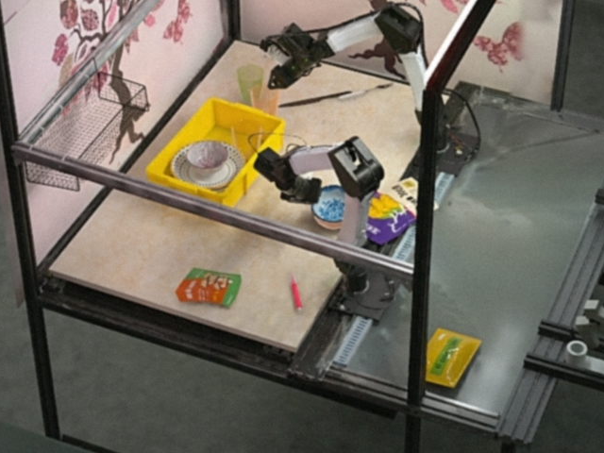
How much distance separates the camera from the yellow food packet located at (x=453, y=354)? (in meters) That's 3.92 meters.
Please tell me the depth of pixel (x=329, y=275) as seen from the camera. (in meters) Looks like 4.17 meters.
between pixel (x=150, y=238) and pixel (x=29, y=358) which is further from camera Pixel (x=29, y=358), it's more distant.
If you measured from the camera, would pixel (x=287, y=252) or pixel (x=574, y=386) be closer? Pixel (x=287, y=252), I think.
Please tell me the depth of pixel (x=550, y=407) as seen from the camera. (in meters) It's 4.83 meters away.
Where along the depth axis is pixel (x=111, y=29), counting from the camera? (in meters) The depth is 4.28 meters.
